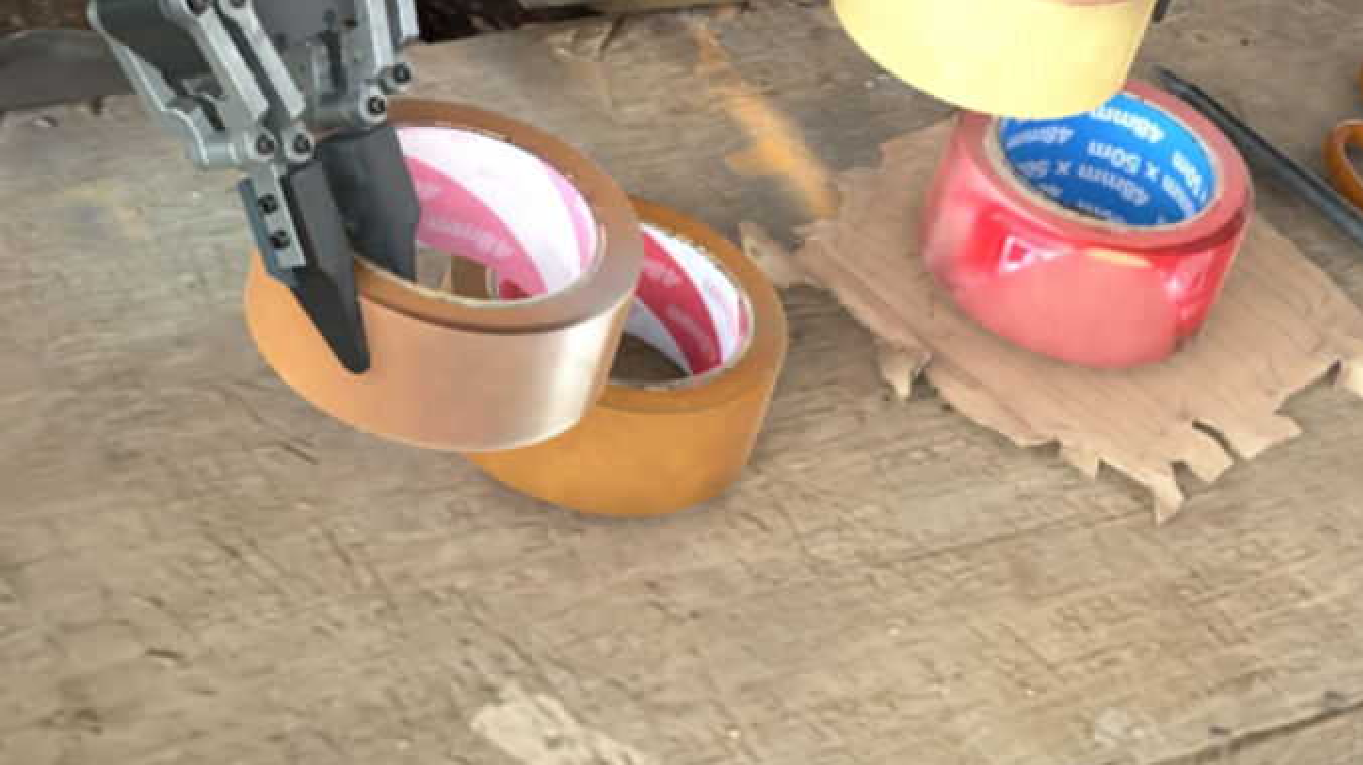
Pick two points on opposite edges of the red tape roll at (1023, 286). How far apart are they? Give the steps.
Actual size ≈ 10.0 cm
Edge pixels: (942, 154), (1225, 274)
Apparent size = √((1225 − 942)² + (274 − 154)²) = 307 px
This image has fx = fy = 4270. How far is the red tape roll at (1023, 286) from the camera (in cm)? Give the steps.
Depth = focal length × actual size ÷ apparent size = 4270 × 10.0 ÷ 307 = 139.1 cm
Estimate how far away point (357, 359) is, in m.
1.144
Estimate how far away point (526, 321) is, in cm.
115.1
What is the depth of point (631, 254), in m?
1.189
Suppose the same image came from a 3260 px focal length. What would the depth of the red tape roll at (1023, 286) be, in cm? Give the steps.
Depth = focal length × actual size ÷ apparent size = 3260 × 10.0 ÷ 307 = 106.2 cm
